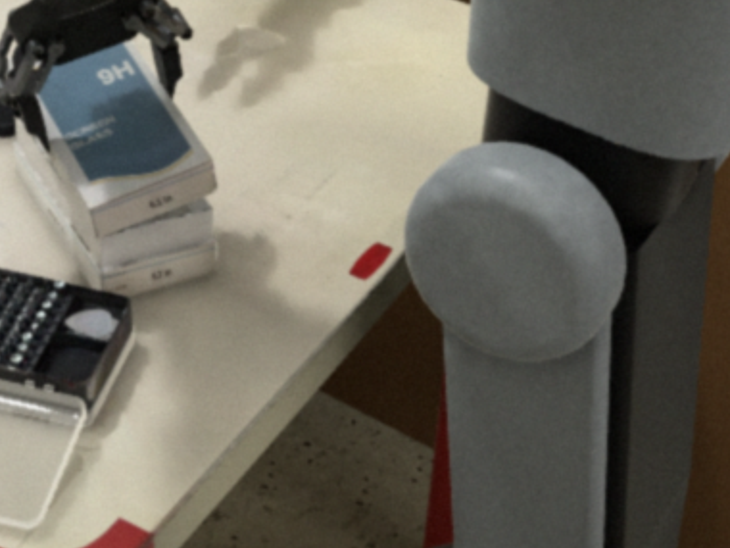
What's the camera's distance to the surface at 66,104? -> Maybe 42.7in.
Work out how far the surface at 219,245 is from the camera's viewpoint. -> Estimated at 45.6in.
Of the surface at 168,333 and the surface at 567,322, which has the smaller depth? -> The surface at 567,322 is the nearer one.
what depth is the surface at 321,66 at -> About 53.5in.
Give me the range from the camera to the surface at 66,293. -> It's 41.4in away.
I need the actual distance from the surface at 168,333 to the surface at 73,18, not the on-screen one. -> About 8.8in.
